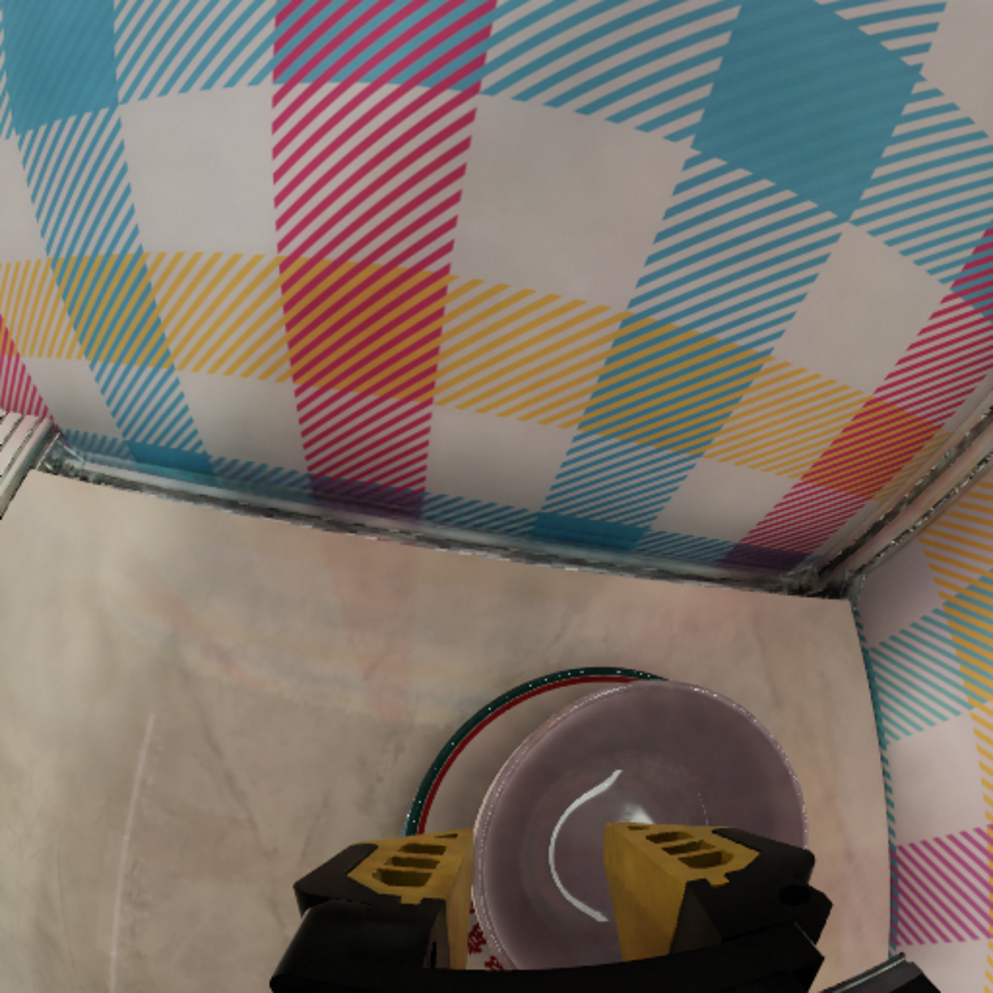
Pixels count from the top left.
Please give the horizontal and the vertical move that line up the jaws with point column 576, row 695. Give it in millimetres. 30 mm to the right and 2 mm up
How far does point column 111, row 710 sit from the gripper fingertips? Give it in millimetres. Around 251 mm
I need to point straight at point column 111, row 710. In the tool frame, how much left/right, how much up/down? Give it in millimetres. 234 mm to the left and 19 mm down
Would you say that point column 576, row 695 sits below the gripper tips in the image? No
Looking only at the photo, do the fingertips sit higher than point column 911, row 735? No
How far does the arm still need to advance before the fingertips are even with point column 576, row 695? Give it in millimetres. Around 128 mm
